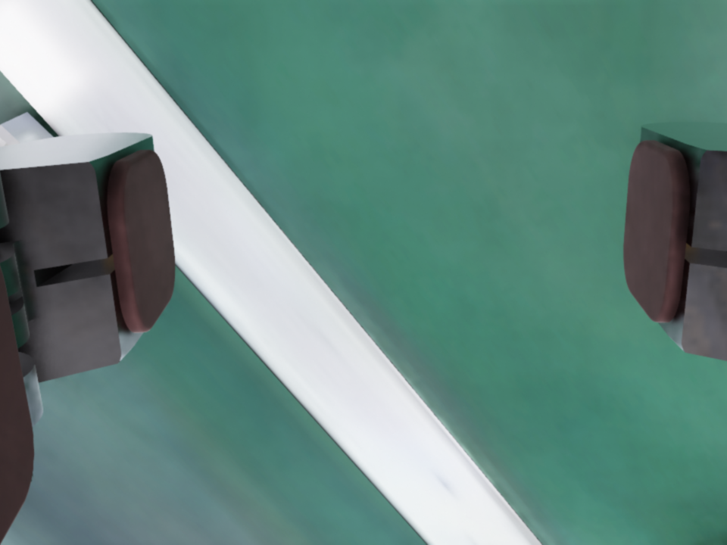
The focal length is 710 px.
camera depth of the spot at pixel (251, 292) - 11.2 inches
further back: the spot at pixel (651, 446) or the spot at pixel (590, 151) - the spot at pixel (651, 446)
distance camera to the spot at pixel (226, 255) - 11.0 inches
estimated depth of the spot at pixel (432, 409) - 11.5 inches
